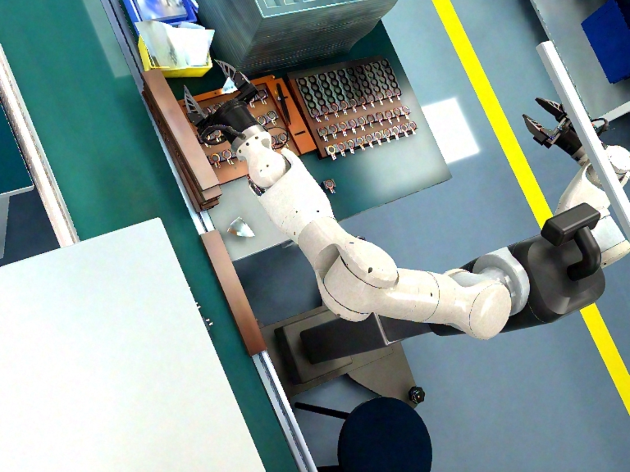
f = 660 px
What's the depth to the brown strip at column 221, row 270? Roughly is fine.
Approximately 5 feet
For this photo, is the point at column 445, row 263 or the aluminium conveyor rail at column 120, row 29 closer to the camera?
The aluminium conveyor rail at column 120, row 29
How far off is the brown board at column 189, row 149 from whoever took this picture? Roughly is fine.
Approximately 5 feet
